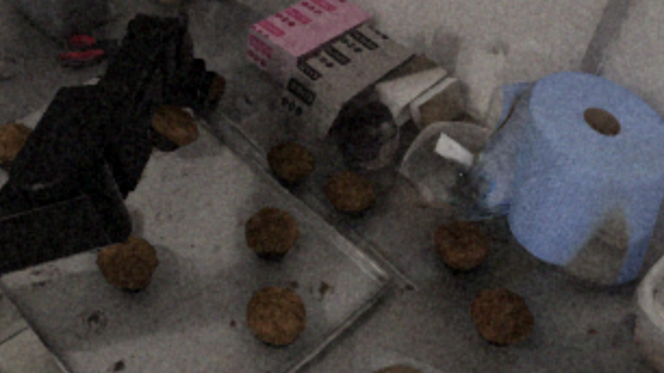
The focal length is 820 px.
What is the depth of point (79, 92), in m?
0.871
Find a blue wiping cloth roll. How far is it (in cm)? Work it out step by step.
Position in the image: (573, 196)
Endpoints: (542, 264), (603, 78)
Apparent size = sqrt((603 - 542)^2 + (264 - 78)^2) = 196 px
Physical size ≈ 27.0 cm
Distance from the camera = focal length * physical size / apparent size = 820 * 27.0 / 196 = 113.0 cm
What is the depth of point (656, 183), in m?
1.030
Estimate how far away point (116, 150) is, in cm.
83.2
